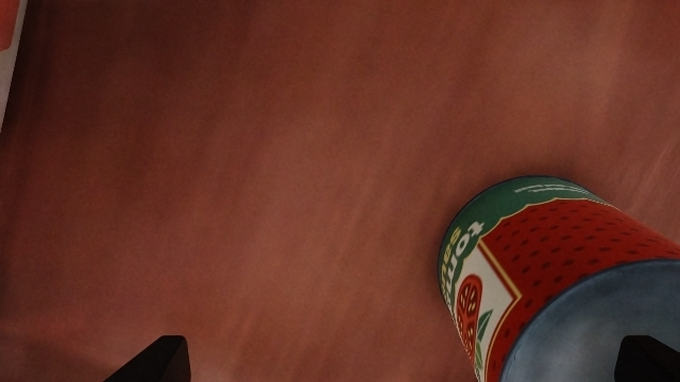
The segment joining the surface at (551,41) and the surface at (460,153) has a length of 4.7cm.
The z-distance from the camera to the surface at (51,14) is 18.8cm.
Given the surface at (589,364) and the surface at (509,180), the farther one from the lens is the surface at (509,180).
The surface at (128,309) lies at roughly 21.4cm from the camera.
The camera's distance to the surface at (551,41) comes out to 19.0cm.
